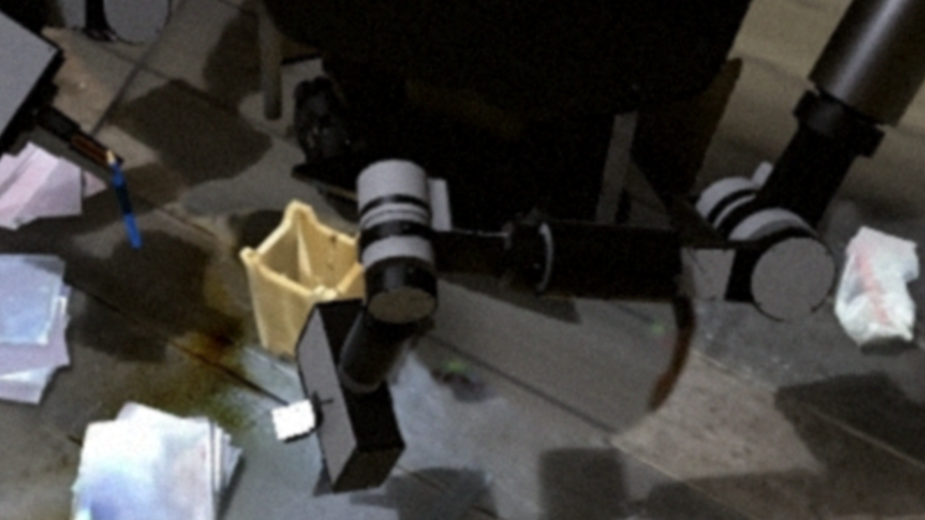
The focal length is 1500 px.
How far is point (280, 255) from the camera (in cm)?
153.2
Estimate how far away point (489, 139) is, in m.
1.640
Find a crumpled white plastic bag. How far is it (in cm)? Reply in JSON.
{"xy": [870, 266], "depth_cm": 176.0}
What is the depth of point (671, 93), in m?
1.433
